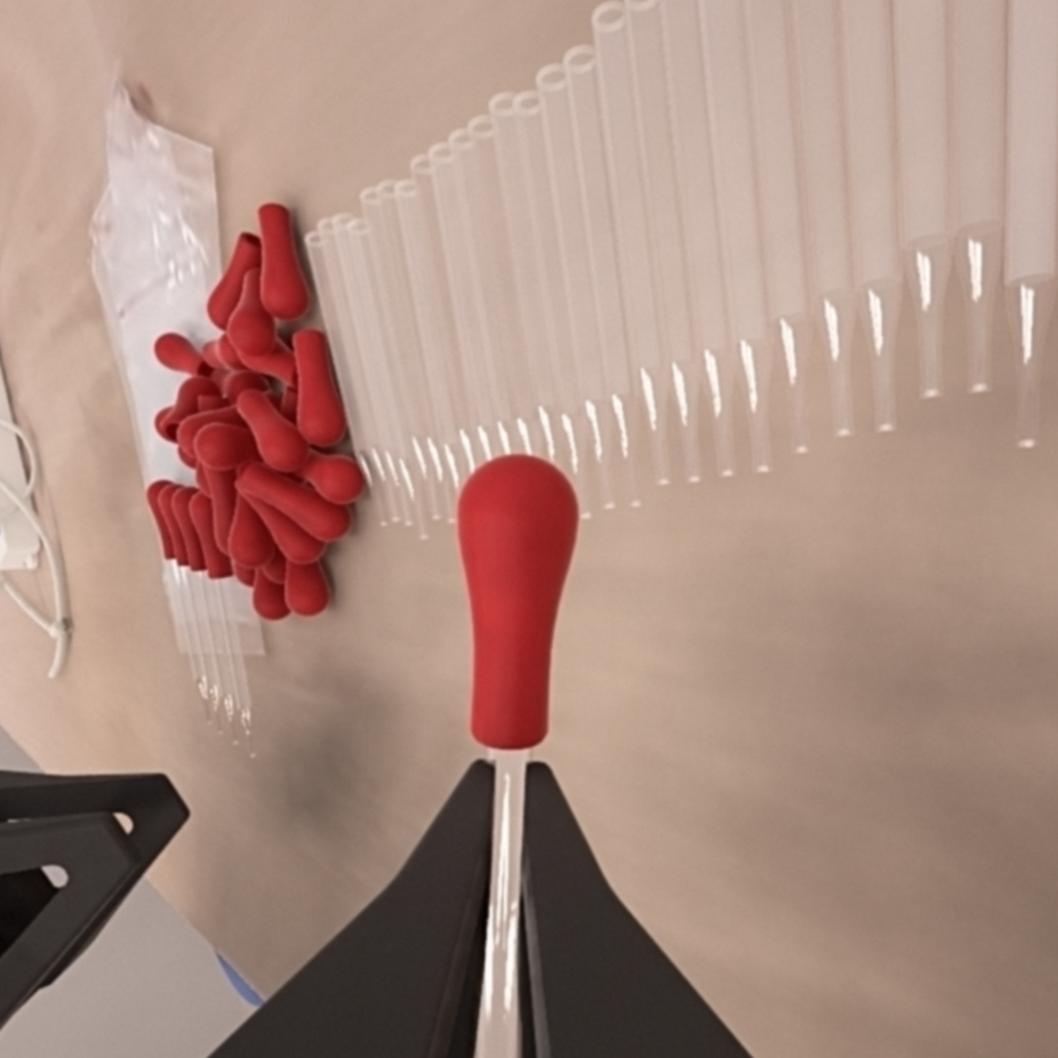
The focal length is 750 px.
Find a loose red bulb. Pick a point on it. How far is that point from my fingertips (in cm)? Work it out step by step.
Where the fingertips would meet: at (509, 793), depth ≈ 10.8 cm
Loose red bulb: at (318, 420), depth ≈ 24.0 cm
Ahead = object depth − fingertip depth = 24.0 − 10.8 = 13.2 cm
Right of the fingertips ≈ -7.0 cm
Down from the fingertips ≈ -8.7 cm
Distance = √(ahead² + right² + down²) = √(13.2² + (-7.0)² + (-8.7)²) = 17.3 cm
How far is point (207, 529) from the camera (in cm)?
31.6
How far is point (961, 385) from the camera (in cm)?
12.2
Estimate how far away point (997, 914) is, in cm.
13.0
